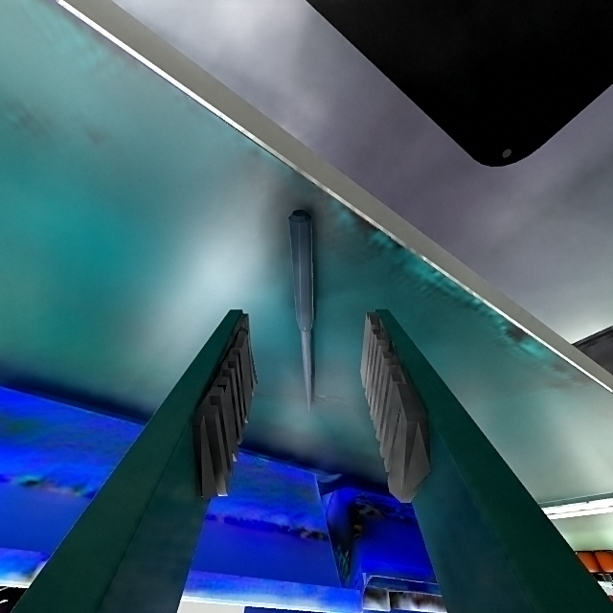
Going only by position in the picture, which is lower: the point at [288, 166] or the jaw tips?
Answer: The jaw tips
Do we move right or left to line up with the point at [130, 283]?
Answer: left
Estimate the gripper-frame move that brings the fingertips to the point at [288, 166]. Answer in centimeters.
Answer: left 0.6, up 5.3, forward 1.6
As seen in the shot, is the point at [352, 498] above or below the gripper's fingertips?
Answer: Below
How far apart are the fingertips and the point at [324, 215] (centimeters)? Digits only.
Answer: 4.4
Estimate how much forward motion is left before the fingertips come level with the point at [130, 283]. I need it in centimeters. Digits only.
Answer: 3.7
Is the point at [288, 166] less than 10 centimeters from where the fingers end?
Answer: Yes
